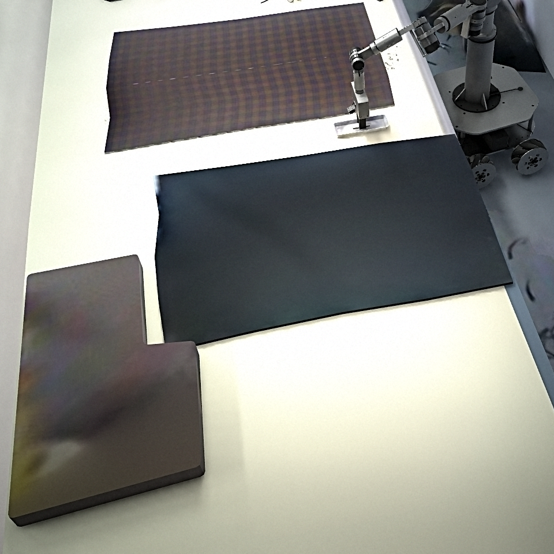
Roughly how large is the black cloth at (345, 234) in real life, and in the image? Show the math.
True size ≈ 125.2 cm
Edge pixels: (155, 262), (488, 214)
Size in pixels = √((488 - 155)² + (262 - 214)²) = 336 px
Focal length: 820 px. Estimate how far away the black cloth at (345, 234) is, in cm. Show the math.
Distance from the camera = focal length · true size / size in pixels = 820 · 125.2 / 336 = 305.5 cm
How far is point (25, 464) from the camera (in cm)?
246.7
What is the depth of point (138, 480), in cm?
241.4
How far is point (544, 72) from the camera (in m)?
4.86
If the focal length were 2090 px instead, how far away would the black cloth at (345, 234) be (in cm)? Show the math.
Distance from the camera = focal length · true size / size in pixels = 2090 · 125.2 / 336 = 778.8 cm
